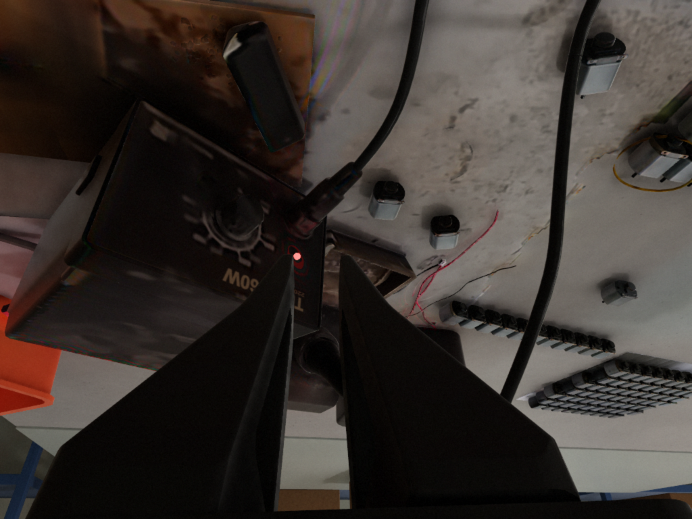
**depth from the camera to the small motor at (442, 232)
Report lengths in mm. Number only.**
278

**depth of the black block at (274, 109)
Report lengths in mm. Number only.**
195

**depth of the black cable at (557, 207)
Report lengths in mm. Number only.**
173

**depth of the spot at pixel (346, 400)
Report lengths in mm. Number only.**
104

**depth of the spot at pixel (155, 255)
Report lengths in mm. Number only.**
171

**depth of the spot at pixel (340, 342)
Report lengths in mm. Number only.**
113

